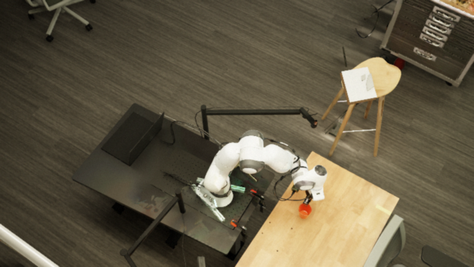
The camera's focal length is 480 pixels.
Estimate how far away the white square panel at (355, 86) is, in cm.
329.8
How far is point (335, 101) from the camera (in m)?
3.779
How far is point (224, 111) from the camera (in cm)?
290.0
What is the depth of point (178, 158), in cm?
306.7
